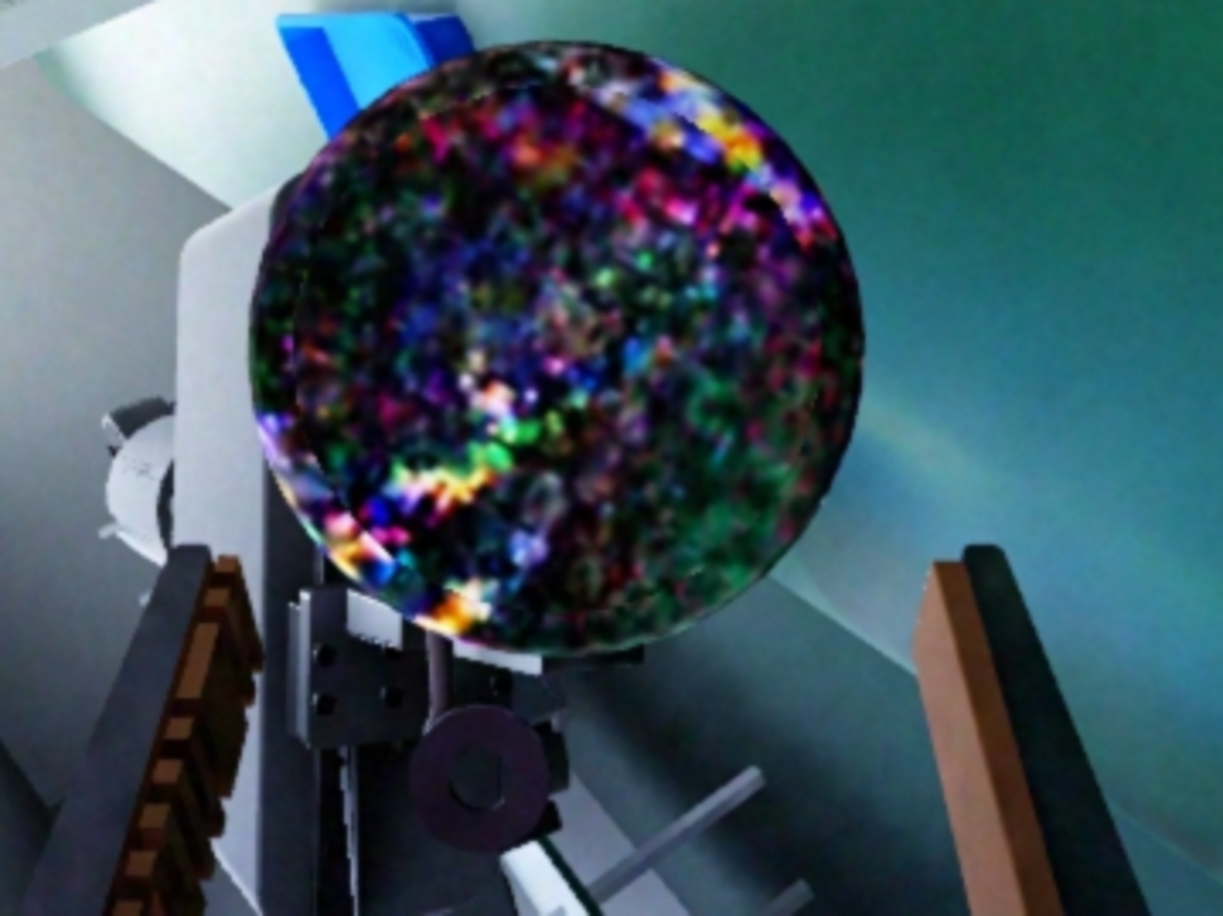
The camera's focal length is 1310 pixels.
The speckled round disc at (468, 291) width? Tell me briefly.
Looks like 0.072 meters.
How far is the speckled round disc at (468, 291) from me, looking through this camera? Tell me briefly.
Around 0.155 meters.
